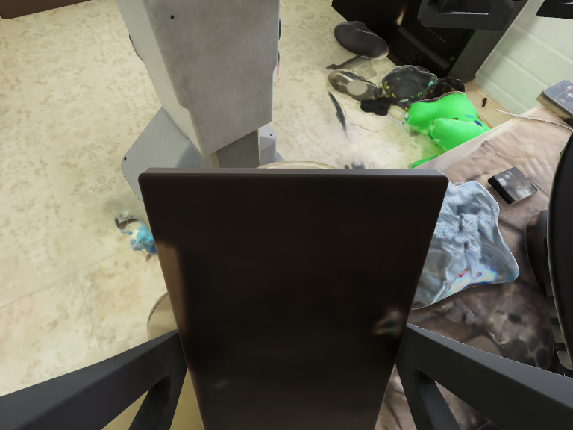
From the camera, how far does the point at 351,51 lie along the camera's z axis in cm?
175.5

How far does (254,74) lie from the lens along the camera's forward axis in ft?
1.56

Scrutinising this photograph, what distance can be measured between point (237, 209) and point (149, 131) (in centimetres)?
91.8

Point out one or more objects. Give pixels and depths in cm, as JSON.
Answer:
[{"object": "blue toy", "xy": [135, 232], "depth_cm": 114.0}, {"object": "small black box", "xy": [507, 185], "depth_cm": 41.5}, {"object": "black rectangular slab", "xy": [283, 336], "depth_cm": 9.0}]

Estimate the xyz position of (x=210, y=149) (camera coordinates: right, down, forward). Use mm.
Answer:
(-142, -122, 544)

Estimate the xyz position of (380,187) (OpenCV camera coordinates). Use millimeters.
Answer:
(22, -6, 67)

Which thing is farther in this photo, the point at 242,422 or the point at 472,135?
the point at 472,135

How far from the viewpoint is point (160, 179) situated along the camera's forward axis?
6.6 cm

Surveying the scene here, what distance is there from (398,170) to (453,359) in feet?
0.14

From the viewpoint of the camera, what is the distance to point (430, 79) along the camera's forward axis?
1472 mm

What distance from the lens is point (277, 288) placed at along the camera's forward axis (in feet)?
0.27

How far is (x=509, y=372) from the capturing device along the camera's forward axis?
0.170ft

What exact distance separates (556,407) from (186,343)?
8.7cm

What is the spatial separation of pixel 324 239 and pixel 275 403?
0.239ft

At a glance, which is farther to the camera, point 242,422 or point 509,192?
point 509,192

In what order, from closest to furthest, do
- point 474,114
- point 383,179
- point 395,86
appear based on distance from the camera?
1. point 383,179
2. point 474,114
3. point 395,86

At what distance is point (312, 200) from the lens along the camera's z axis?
2.70 inches

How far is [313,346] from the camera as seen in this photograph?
9.2 cm
